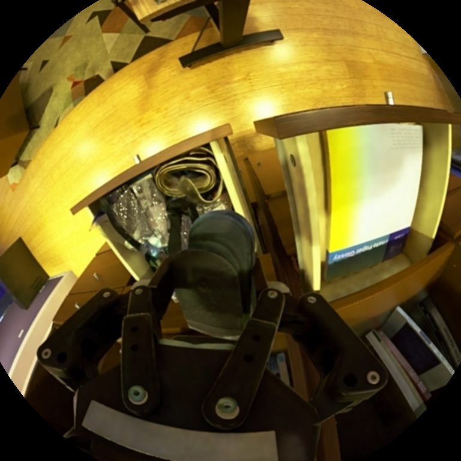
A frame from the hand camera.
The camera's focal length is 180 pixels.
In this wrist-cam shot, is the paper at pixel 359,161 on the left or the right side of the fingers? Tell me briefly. Right, judging by the image.
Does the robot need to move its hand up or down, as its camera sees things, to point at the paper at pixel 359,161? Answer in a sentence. Shift up, then it points at the paper at pixel 359,161.
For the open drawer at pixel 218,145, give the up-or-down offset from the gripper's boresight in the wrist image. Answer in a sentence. Move 10.0 cm up.
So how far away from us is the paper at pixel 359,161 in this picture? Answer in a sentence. It's 19.9 cm away.
